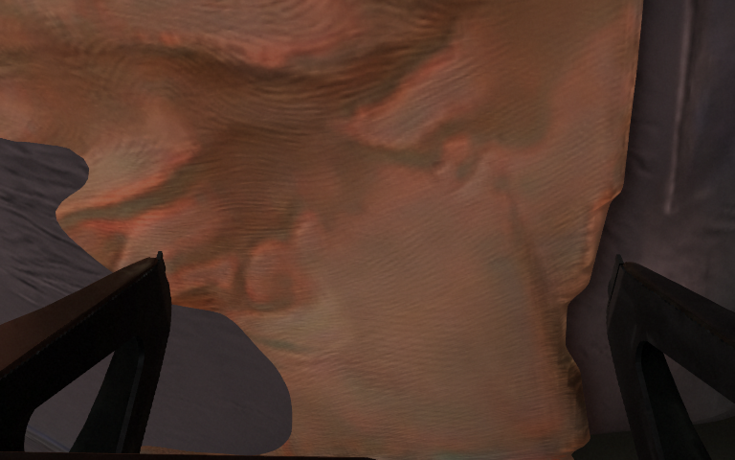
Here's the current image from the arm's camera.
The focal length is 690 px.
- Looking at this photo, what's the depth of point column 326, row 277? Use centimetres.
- 28.4 cm
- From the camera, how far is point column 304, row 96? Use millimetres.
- 207 mm
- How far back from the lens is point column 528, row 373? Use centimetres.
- 33.9 cm
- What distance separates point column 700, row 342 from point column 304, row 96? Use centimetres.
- 13.4 cm
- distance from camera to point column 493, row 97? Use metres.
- 0.205 m
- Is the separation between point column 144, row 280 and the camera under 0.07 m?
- no
